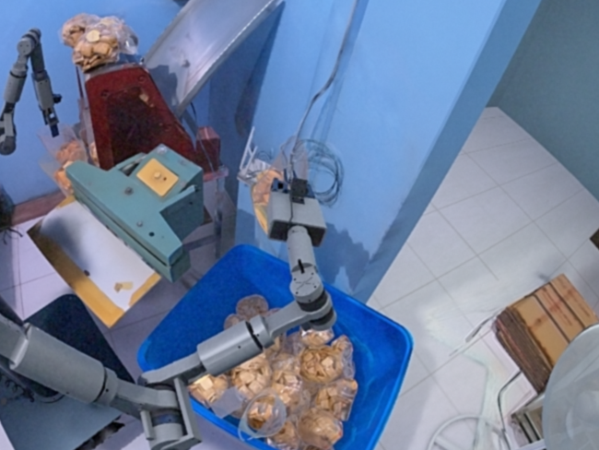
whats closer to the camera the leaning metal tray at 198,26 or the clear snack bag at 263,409 clear snack bag
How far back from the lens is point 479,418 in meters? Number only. 1.403
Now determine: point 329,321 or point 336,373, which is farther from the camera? point 336,373
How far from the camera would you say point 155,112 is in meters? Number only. 1.060
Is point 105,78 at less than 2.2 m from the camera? Yes
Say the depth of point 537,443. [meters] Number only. 0.954
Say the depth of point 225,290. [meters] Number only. 1.317
